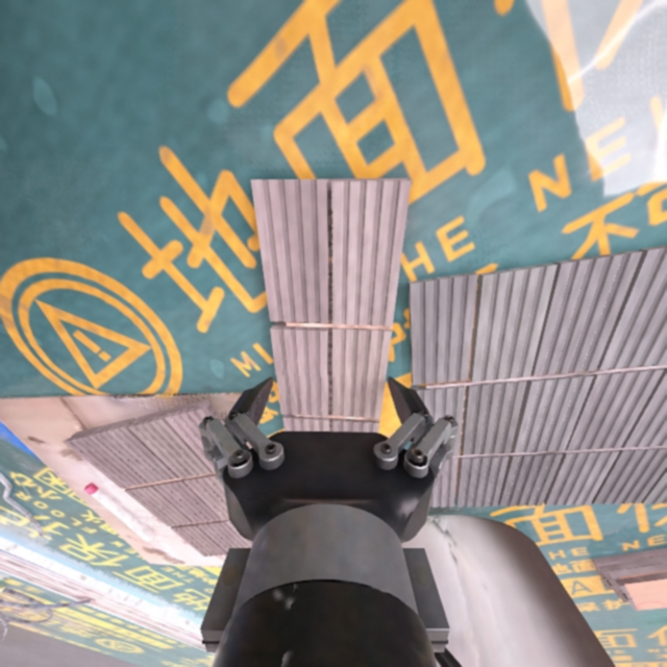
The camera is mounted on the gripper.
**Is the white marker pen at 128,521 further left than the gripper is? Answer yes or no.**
yes

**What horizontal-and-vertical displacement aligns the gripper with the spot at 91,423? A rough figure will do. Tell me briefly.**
Move 28 cm left and 8 cm down.

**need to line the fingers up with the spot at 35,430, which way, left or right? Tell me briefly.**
Easy: left.

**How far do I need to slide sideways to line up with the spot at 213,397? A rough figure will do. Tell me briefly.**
Should be 12 cm left.

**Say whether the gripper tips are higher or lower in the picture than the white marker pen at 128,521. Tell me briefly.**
The gripper tips are higher in the picture.

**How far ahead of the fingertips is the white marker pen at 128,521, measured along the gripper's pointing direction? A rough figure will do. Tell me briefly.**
6 cm along the approach axis.

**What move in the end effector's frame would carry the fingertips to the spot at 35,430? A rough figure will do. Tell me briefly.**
It's 37 cm left, 10 cm down and 4 cm forward.

